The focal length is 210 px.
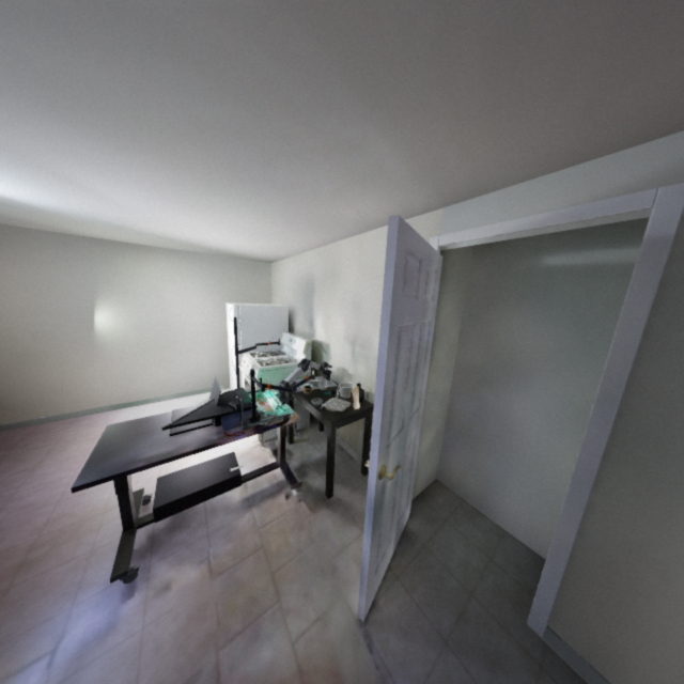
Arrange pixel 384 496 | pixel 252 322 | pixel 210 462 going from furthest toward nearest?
pixel 252 322, pixel 210 462, pixel 384 496

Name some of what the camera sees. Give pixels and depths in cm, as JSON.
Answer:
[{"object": "white door", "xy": [392, 422], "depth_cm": 102.8}]

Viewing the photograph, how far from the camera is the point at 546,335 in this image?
4.482 feet

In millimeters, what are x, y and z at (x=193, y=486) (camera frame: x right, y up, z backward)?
(-1153, -1129, -1630)

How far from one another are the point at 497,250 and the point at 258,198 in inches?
67.21

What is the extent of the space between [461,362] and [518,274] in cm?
76.7

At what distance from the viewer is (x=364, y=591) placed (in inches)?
42.80

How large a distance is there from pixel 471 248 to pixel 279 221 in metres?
1.562

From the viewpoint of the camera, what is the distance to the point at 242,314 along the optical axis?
2.805 metres

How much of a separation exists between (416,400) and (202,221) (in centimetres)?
225.0

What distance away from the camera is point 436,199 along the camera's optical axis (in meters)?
1.229

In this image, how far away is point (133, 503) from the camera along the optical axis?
1419 mm

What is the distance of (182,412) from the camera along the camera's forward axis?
1.668 m

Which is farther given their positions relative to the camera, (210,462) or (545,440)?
(210,462)

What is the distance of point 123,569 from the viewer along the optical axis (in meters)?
1.198

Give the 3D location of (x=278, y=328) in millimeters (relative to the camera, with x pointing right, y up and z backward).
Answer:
(-949, 199, -3122)

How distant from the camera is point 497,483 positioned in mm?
1659

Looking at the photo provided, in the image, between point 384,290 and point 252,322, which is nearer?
point 384,290
